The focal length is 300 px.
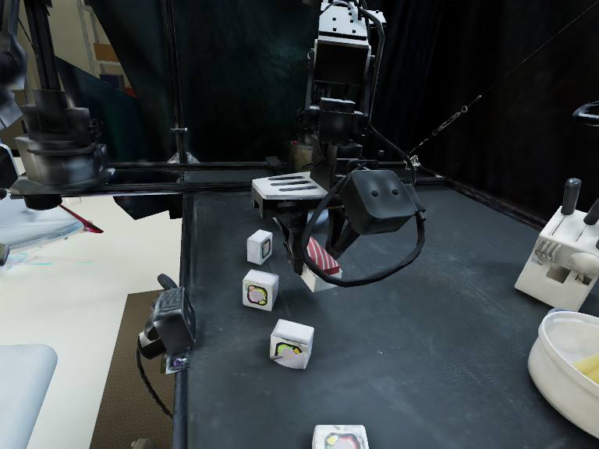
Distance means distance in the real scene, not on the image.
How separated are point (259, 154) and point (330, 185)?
2.175ft

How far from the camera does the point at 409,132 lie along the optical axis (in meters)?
1.00

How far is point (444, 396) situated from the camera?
0.28 metres

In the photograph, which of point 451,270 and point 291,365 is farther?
point 451,270

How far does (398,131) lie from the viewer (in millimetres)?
977

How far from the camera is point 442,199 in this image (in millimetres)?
781

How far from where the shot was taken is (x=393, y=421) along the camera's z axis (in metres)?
0.26

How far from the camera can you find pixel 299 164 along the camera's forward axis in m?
0.74

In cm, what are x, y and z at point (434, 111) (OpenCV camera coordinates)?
(43.1, -36.2, 93.6)

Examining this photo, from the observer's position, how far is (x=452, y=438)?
24.6cm

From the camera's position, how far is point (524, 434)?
0.25 meters

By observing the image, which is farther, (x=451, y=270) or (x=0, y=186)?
(x=451, y=270)

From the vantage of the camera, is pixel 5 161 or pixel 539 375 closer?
pixel 539 375

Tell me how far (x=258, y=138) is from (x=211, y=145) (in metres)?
0.14

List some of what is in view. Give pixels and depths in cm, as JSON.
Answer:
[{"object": "toy kitchen knife", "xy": [596, 210], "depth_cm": 34.4}, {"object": "white sushi slice", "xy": [287, 348], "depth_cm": 28.4}]

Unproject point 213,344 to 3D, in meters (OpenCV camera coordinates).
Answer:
(-0.089, 0.125, 0.317)

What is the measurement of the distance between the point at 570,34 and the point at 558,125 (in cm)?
17.6

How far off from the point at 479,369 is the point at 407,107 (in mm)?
847
